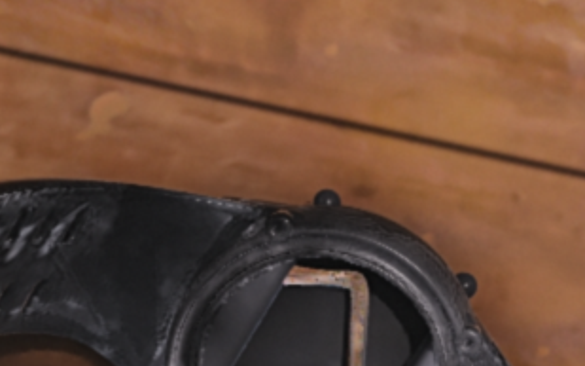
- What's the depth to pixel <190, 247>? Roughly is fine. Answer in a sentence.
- In camera coordinates, pixel <190, 247> has a depth of 6 inches.
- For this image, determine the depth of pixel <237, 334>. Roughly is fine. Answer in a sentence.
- The distance between the camera and pixel <237, 334> comes out to 6 inches.
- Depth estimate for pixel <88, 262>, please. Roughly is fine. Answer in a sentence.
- Pixel <88, 262> lies at roughly 5 inches from the camera.
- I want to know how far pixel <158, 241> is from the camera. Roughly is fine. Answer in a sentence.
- Pixel <158, 241> lies at roughly 6 inches from the camera.
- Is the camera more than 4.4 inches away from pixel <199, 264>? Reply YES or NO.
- YES
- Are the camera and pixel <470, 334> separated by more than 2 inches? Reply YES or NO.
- YES
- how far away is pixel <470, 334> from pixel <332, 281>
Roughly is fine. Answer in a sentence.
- A straight line from pixel <332, 281> to pixel <470, 334> would be 1 inch long.
